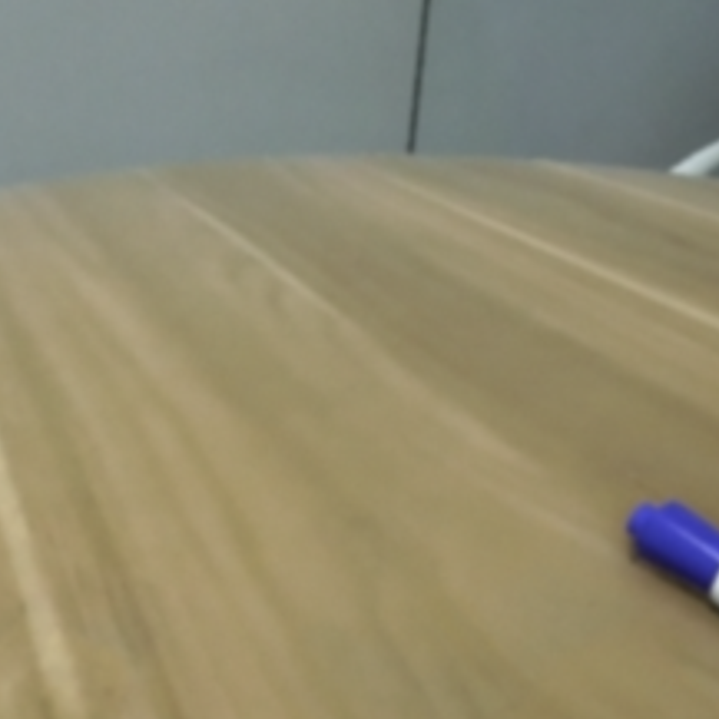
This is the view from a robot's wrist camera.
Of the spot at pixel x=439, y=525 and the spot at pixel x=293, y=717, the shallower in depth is the spot at pixel x=293, y=717.
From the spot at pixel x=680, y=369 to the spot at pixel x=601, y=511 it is 12.6 centimetres.
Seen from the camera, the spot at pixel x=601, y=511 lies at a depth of 26.0 centimetres.
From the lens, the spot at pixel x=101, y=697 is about 17.4 centimetres away.
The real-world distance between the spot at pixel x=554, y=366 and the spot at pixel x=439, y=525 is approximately 13.3 centimetres.
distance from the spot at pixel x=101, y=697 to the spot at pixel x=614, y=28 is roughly 117.9 centimetres
